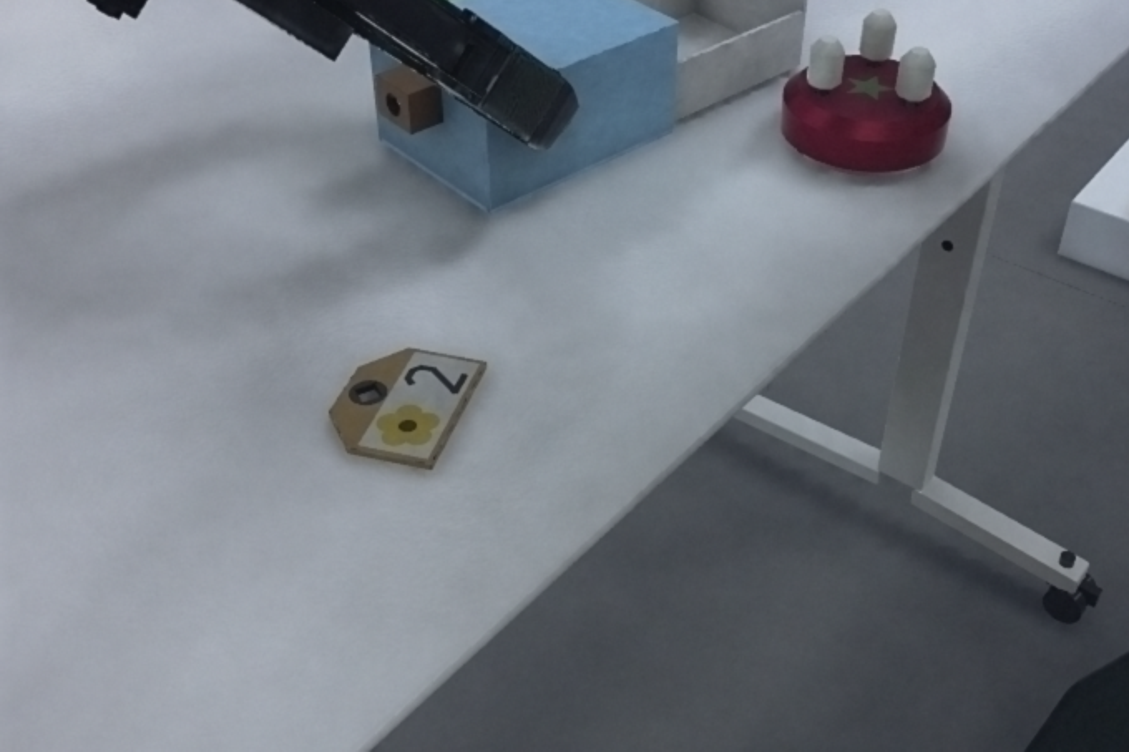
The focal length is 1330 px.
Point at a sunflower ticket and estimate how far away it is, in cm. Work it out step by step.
Location: (409, 402)
Edges: (340, 392), (461, 416)
Apparent span = √((461 - 340)² + (416 - 392)²) = 123 px
Real span ≈ 4.3 cm
Depth = focal length × real span / apparent span = 1330 × 4.3 / 123 = 46.5 cm
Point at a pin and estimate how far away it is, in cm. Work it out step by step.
Location: (824, 63)
Edges: (822, 96), (829, 34)
Apparent span = √((829 - 822)² + (96 - 34)²) = 62 px
Real span ≈ 2.7 cm
Depth = focal length × real span / apparent span = 1330 × 2.7 / 62 = 57.9 cm
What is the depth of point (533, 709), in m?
1.292
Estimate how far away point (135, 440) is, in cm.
43.2
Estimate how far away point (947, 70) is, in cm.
65.3
